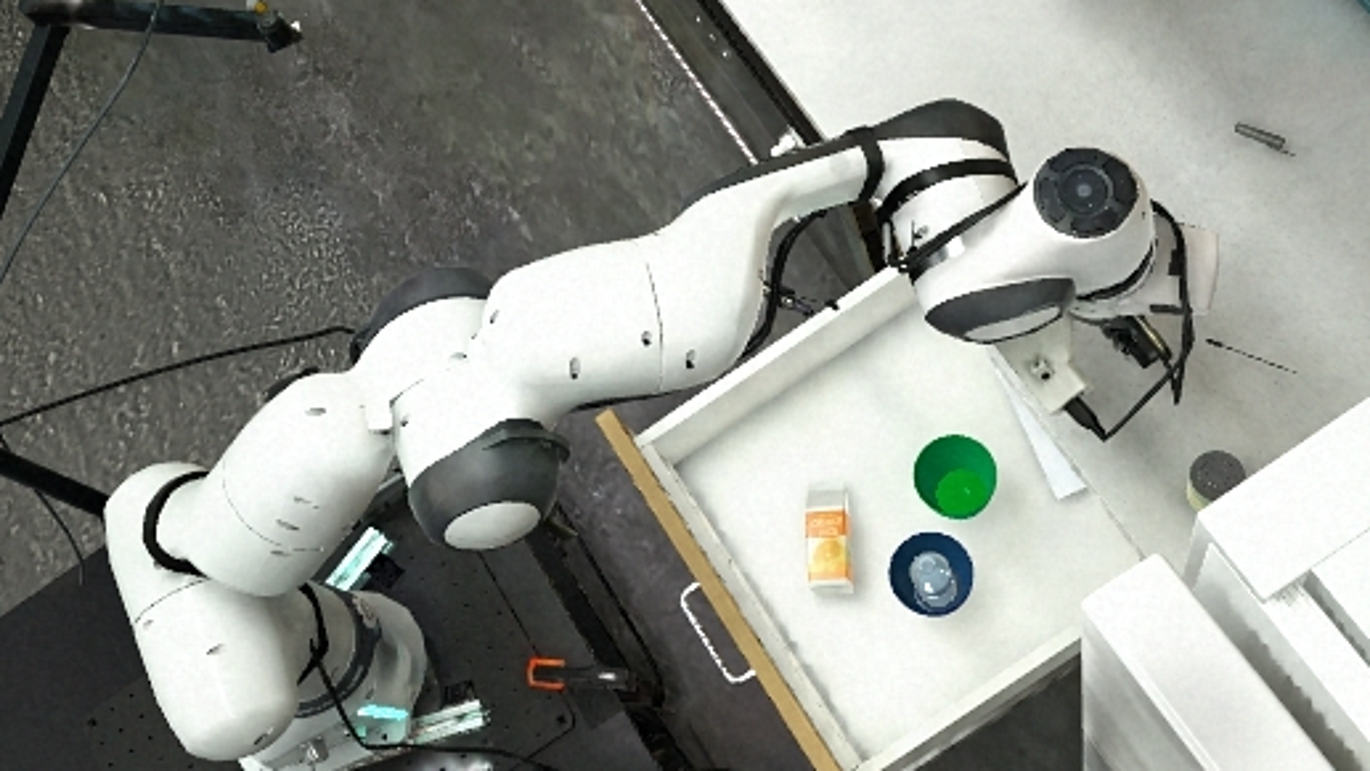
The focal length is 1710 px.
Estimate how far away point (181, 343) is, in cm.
281.2
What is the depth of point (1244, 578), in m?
0.643
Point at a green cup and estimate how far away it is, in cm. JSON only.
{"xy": [960, 488], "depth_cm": 167.6}
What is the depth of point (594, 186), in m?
2.703
